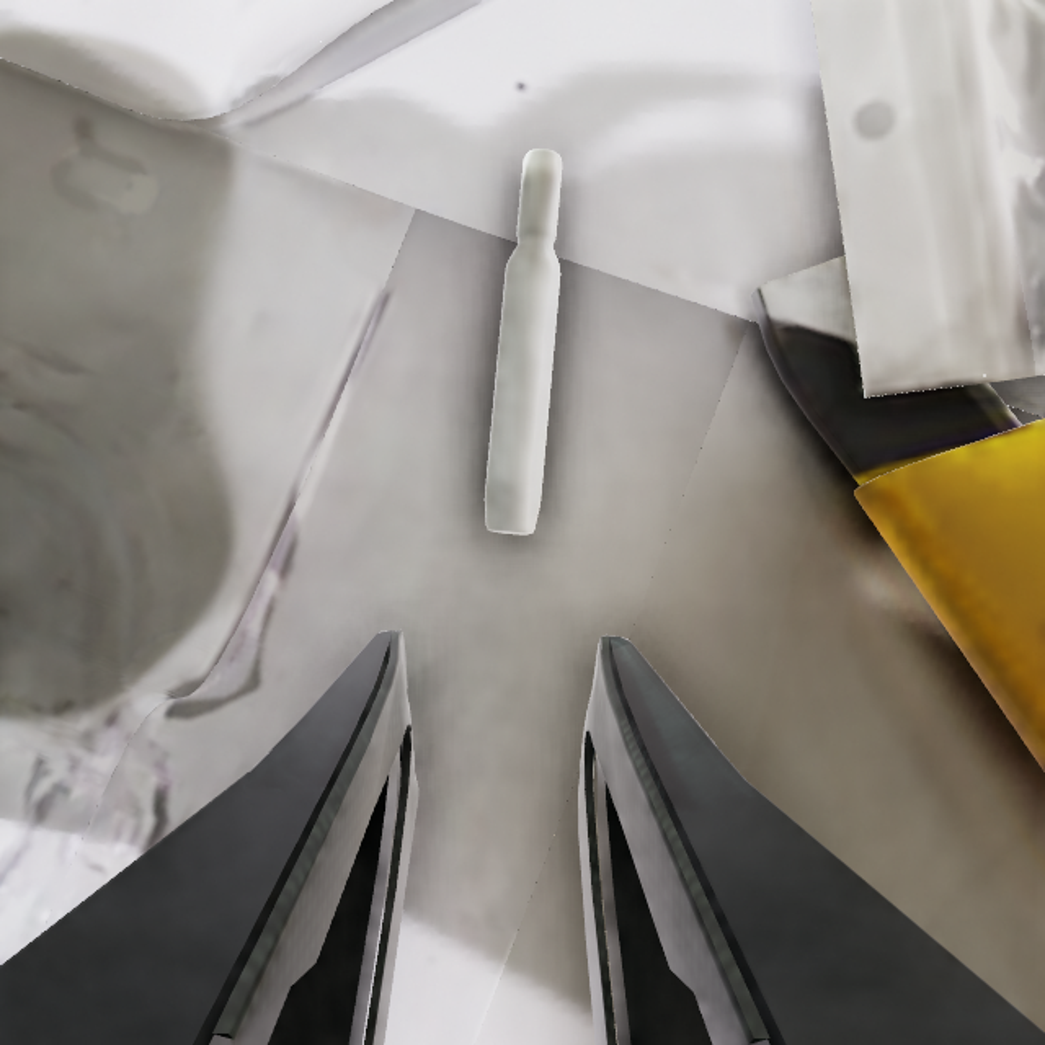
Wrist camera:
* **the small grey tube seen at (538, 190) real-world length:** 6.0 cm.
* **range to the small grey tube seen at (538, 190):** 11.7 cm.
